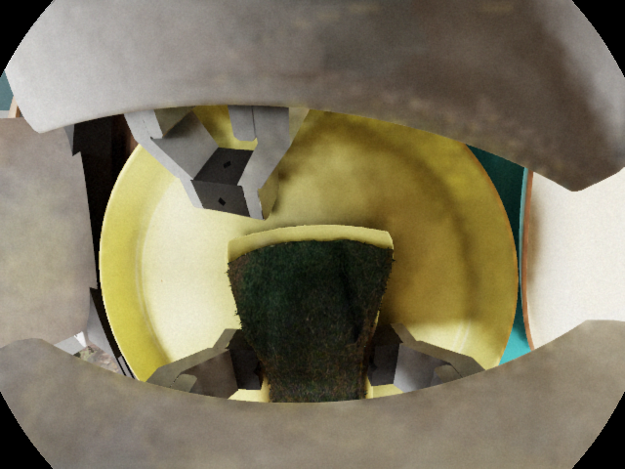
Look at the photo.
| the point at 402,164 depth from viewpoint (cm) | 8.3 |
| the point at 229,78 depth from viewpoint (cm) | 3.2 |
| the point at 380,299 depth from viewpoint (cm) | 6.5 |
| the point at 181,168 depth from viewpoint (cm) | 6.5 |
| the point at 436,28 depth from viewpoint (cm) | 2.0 |
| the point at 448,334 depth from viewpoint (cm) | 8.7 |
